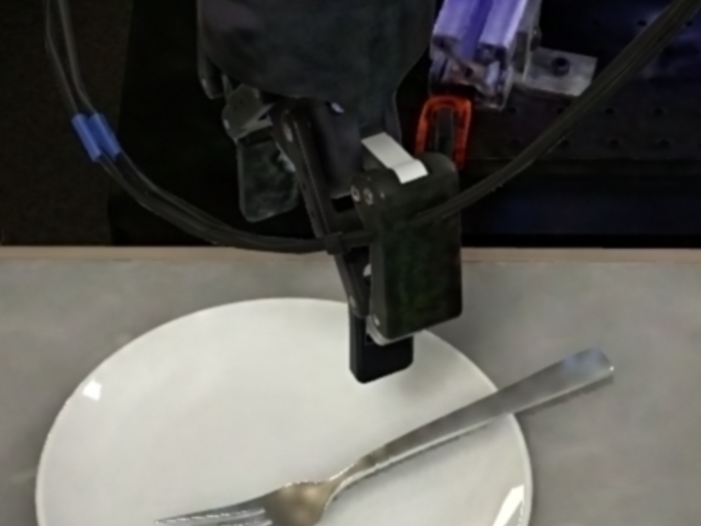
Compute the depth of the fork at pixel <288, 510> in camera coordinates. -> I'd estimate 740 millimetres.
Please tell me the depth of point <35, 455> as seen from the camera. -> 774 millimetres or so.
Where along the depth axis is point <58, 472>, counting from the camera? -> Roughly 738 millimetres.
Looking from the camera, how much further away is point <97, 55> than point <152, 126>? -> 1234 millimetres, approximately.
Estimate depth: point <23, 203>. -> The depth is 2013 millimetres.
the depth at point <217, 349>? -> It's roughly 796 millimetres from the lens.
